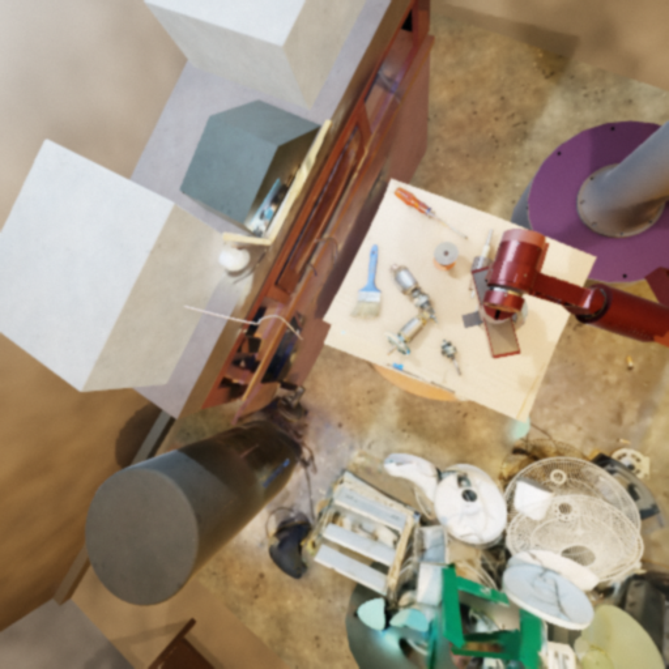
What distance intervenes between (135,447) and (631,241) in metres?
2.279

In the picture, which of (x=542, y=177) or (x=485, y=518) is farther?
(x=485, y=518)

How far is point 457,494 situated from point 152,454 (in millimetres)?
1523

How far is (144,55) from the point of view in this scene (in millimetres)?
870

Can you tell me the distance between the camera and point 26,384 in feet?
3.540

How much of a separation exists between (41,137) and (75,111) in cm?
9.9

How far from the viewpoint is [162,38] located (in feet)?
2.901

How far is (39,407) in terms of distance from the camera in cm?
116.3

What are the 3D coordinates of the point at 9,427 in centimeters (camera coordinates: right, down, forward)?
(-103.6, 29.8, 110.9)

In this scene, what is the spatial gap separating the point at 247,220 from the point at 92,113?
0.529 meters

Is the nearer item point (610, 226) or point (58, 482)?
point (610, 226)

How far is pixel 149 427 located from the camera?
5.886 ft

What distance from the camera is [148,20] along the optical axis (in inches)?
32.96

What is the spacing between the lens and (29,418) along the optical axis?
1153 millimetres

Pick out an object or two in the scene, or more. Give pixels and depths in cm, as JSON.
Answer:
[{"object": "angular box", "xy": [238, 143], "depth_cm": 69.7}, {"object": "red handled screwdriver", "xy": [413, 203], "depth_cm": 94.3}, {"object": "rotor", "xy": [413, 326], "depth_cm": 90.1}, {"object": "brown wooden furniture", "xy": [337, 186], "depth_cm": 98.7}, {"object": "blue handled paint brush", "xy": [371, 301], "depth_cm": 95.7}]

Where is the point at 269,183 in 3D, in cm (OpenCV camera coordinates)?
(-13.1, -30.7, 70.7)

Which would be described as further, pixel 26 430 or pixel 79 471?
pixel 79 471

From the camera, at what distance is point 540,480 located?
1.398 meters
